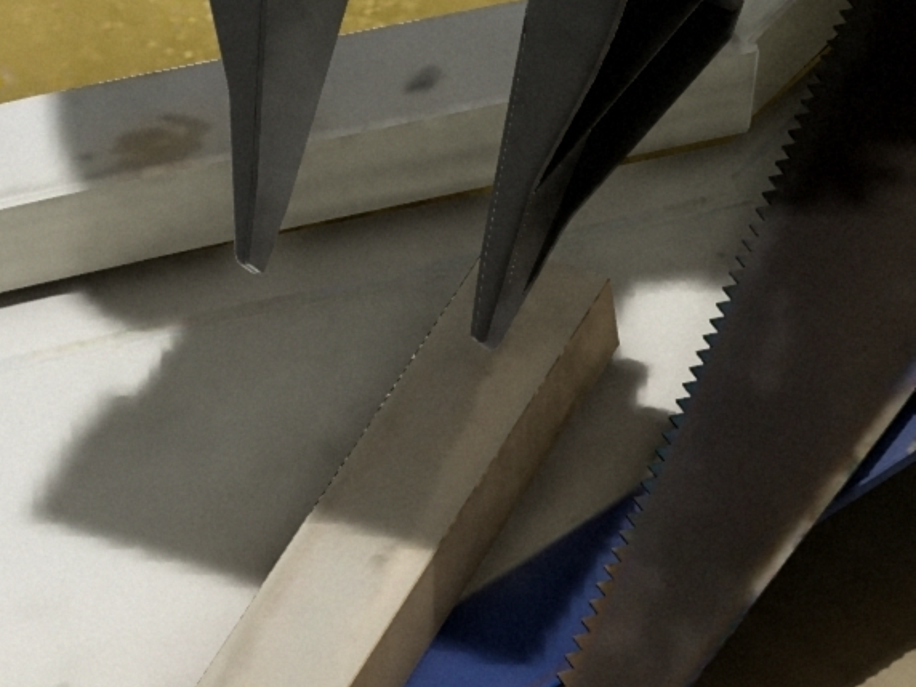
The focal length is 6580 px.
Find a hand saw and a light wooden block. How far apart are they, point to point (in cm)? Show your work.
Hand saw: at (707, 511), depth ≈ 128.3 cm
Light wooden block: at (433, 444), depth ≈ 128.0 cm
Difference across the image ≈ 5.5 cm
Depth difference = 128.3 - 128.0 = 0.3 cm
Total distance = sqrt(difference across the image^2 + depth difference^2) = sqrt(5.5^2 + 0.3^2) = 5.5 cm
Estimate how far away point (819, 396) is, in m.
1.303
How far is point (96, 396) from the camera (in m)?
1.328
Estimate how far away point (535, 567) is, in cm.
129.0
